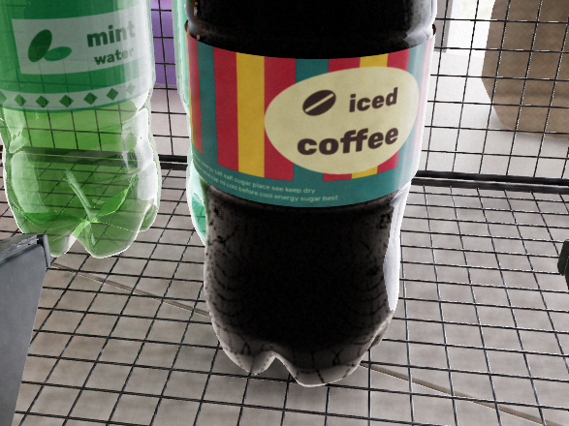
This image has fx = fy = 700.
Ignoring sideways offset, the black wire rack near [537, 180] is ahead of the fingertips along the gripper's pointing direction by 20.6 centimeters.
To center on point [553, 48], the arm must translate right.
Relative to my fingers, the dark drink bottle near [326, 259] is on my right.
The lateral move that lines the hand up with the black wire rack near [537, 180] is 12.7 centimeters right.
